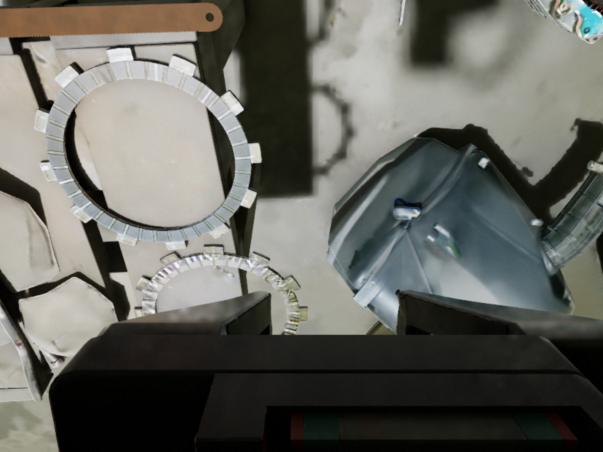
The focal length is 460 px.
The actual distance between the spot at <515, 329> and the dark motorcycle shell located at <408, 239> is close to 18 in.
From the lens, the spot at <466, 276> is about 19 in away.
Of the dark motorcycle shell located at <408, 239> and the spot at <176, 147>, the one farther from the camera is the dark motorcycle shell located at <408, 239>.
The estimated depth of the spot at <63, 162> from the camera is 10 in.
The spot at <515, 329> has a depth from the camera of 3 in.
